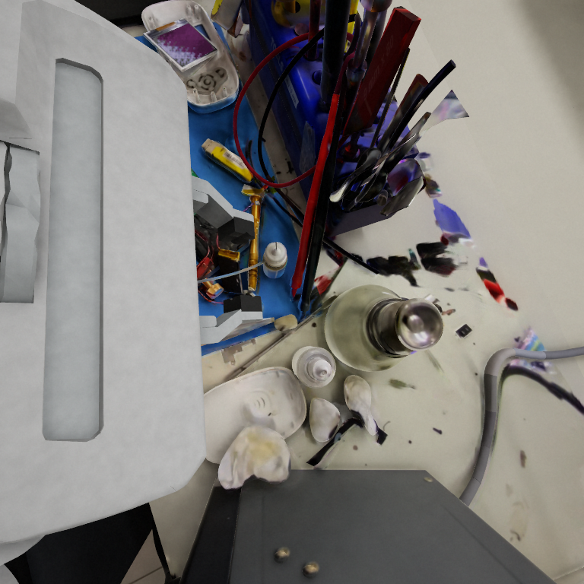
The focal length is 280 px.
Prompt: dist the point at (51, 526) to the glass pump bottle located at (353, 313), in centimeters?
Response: Looks like 20.3 cm.

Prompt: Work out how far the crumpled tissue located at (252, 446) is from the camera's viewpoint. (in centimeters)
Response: It's 23.6 cm away.

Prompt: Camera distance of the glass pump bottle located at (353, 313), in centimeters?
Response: It's roughly 23.6 cm from the lens.

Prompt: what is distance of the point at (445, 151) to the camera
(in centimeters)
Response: It's 33.2 cm away.

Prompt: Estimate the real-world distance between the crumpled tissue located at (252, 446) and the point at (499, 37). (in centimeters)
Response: ~56.2 cm

